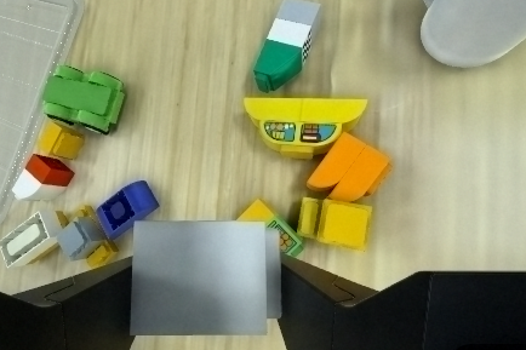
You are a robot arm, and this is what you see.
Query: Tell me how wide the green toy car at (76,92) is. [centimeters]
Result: 5.6 cm wide.
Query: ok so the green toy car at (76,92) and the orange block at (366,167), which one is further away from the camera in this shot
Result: The green toy car, by depth.
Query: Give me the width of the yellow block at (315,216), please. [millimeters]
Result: I'd say 32 mm.
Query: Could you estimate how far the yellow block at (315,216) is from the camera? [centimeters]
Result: Looks like 21.4 cm.
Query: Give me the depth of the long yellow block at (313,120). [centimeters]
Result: The long yellow block at (313,120) sits about 21.4 cm away.
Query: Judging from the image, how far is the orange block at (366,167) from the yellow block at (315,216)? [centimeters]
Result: Estimated: 5.1 cm.
